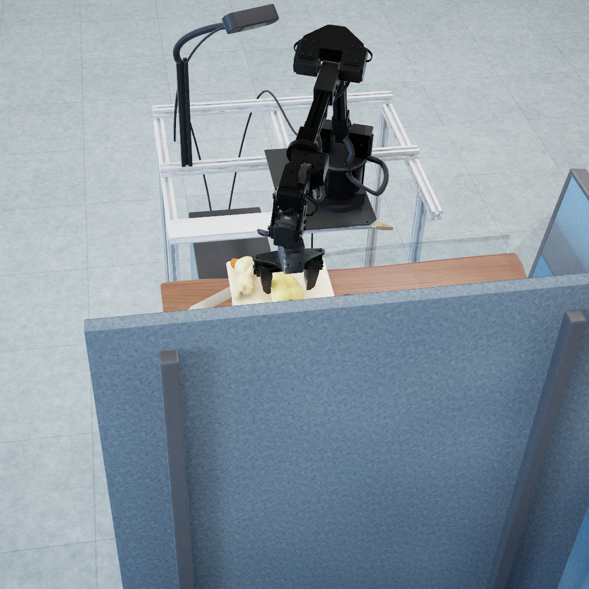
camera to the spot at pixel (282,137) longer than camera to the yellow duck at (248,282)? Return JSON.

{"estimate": true}

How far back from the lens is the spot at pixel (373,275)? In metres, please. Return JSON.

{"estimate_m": 1.64}

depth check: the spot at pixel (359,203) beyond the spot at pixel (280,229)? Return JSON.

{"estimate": true}

